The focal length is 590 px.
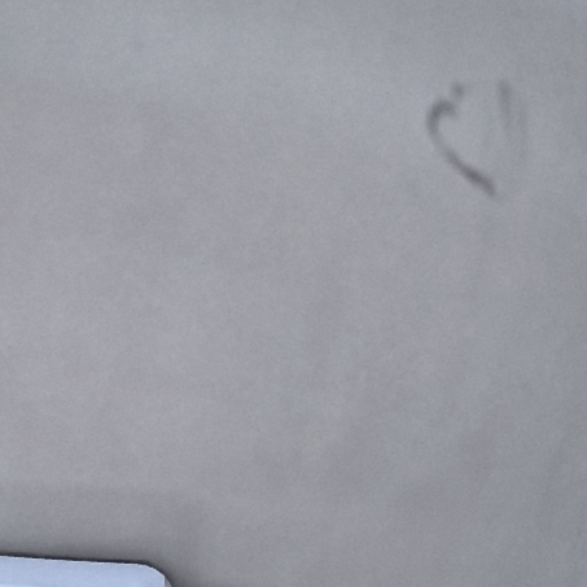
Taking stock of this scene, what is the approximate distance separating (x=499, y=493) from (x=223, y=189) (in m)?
0.115

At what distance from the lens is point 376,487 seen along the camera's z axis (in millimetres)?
152

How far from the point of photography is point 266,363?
147 mm

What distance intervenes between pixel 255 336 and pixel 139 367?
0.099 ft

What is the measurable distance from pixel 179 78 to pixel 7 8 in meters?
0.052

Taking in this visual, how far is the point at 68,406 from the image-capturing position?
137mm

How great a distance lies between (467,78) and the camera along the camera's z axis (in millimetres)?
159

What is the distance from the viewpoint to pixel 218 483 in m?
0.144

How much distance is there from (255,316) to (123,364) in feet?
0.115

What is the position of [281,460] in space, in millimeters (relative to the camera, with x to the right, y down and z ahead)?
(-3, 43, 147)

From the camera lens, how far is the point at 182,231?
143 millimetres

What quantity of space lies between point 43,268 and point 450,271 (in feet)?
0.346

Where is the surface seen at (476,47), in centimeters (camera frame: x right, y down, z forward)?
(5.5, -7.3, 16.0)

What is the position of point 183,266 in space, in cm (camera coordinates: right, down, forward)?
(-2.7, -0.7, 14.3)

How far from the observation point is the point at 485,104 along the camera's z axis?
16.0 cm

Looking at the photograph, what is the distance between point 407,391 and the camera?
154mm

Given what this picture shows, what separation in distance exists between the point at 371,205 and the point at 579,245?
68mm

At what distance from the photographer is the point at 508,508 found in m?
0.161
